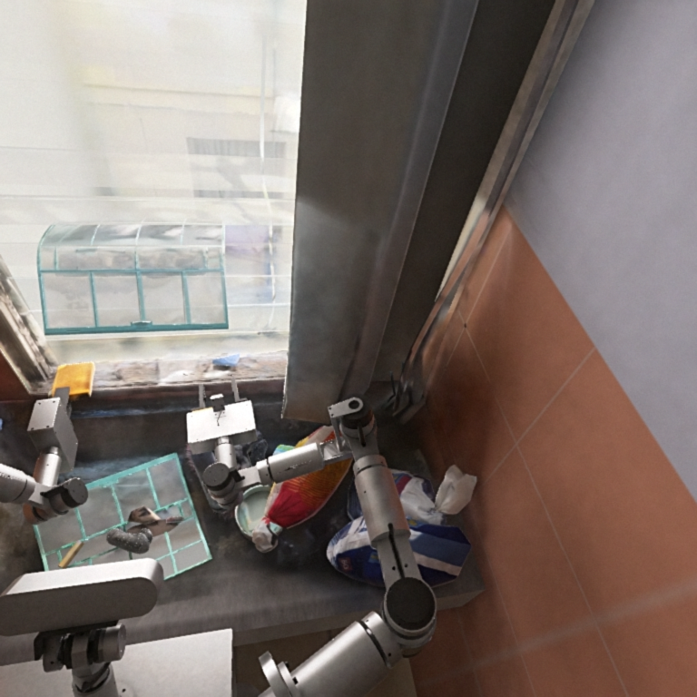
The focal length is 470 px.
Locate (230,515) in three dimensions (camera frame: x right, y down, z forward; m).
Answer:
(-0.294, 0.416, 1.171)

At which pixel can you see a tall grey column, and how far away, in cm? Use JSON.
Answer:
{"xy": [349, 250], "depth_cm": 79.0}

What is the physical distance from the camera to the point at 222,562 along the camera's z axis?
1.101 m

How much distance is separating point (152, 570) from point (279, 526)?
2.153 feet

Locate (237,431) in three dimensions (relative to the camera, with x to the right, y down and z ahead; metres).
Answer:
(-0.241, 0.180, 1.020)

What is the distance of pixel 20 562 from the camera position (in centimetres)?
103.8

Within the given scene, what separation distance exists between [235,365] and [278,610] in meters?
0.587

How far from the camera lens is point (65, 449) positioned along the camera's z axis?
978 millimetres

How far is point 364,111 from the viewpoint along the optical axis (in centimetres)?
62.5

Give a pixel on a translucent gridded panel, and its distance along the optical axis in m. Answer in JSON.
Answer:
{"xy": [156, 275], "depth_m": 0.900}

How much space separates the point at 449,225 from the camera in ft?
3.104

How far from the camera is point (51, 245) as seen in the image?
86.5 centimetres

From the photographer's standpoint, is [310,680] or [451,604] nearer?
[310,680]

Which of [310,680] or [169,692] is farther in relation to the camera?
[310,680]

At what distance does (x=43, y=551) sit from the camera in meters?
1.042

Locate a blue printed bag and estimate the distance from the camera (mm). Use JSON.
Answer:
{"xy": [429, 509], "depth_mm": 1053}

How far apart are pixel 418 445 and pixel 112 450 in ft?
2.582

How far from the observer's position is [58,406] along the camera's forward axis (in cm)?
96.6

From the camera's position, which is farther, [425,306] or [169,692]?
[425,306]

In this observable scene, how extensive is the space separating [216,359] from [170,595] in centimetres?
55.5
